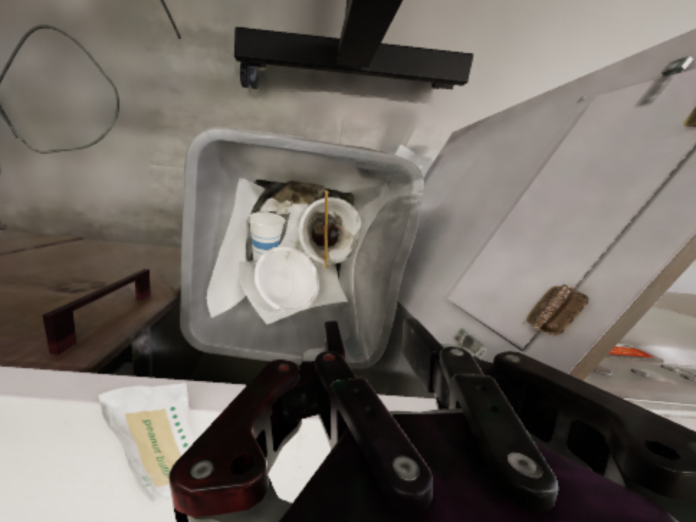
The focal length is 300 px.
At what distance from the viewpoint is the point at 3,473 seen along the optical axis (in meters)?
0.196

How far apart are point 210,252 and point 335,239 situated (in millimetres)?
318

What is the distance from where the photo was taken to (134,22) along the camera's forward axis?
0.849 meters

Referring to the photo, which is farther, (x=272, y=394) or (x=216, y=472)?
(x=272, y=394)

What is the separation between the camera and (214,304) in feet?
1.879

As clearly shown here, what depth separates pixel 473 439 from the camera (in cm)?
8.5

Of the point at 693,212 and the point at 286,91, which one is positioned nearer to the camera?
the point at 693,212

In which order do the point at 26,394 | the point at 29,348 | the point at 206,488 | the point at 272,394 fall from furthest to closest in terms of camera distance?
the point at 29,348
the point at 26,394
the point at 272,394
the point at 206,488

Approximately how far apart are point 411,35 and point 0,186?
1415mm

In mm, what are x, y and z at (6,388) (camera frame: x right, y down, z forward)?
(-275, 103, 192)

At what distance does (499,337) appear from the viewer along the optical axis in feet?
1.308

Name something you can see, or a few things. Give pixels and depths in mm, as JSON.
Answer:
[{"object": "white packet", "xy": [161, 410], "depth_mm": 203}, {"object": "white bowl", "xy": [273, 279], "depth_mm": 710}]

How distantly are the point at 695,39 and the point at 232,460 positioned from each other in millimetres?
606

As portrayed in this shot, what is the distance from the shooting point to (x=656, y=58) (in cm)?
45.1

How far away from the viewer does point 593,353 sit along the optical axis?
31.0 centimetres

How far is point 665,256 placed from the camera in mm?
306

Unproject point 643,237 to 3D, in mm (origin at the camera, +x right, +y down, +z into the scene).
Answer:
(266, -18, 331)

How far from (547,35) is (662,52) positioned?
0.779 metres
